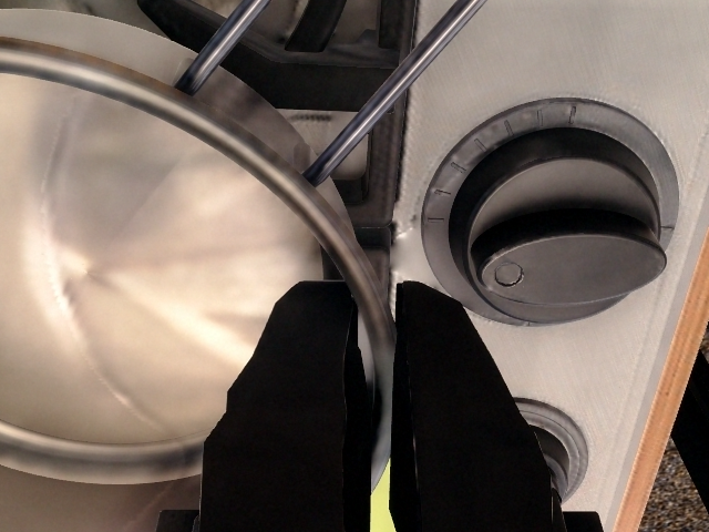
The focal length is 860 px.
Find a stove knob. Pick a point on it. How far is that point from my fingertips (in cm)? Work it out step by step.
Where the fingertips would meet: pixel (373, 348), depth ≈ 12.1 cm
Stove knob: pixel (559, 263), depth ≈ 17.9 cm
Ahead = object depth − fingertip depth = 17.9 − 12.1 = 5.8 cm
Right of the fingertips ≈ 4.0 cm
Down from the fingertips ≈ -1.2 cm
Straight-line distance = √(ahead² + right² + down²) = √(5.8² + 4.0² + (-1.2)²) = 7.1 cm
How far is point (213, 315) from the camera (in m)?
0.141
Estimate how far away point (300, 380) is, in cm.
9.5
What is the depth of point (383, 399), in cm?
11.2
